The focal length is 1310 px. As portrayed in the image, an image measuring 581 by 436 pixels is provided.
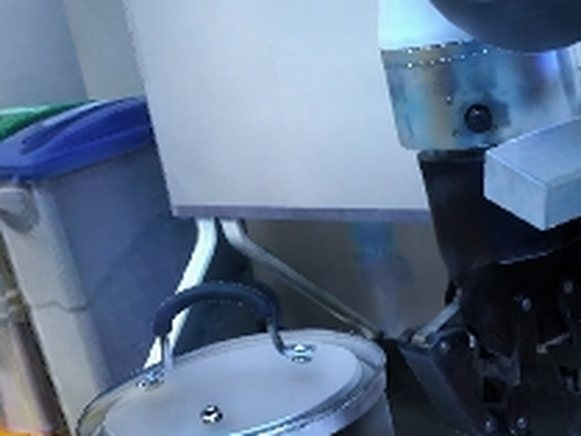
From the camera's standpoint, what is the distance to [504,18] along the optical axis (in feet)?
1.462

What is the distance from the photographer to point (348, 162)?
2.211 m

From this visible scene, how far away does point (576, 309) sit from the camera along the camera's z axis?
0.614m

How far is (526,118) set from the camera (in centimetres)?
55.9

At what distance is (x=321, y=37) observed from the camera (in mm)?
2173

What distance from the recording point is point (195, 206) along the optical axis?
8.383ft

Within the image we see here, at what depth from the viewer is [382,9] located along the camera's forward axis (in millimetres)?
583

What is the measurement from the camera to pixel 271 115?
2321mm

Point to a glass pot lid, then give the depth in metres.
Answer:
[182,431], 0.643 metres
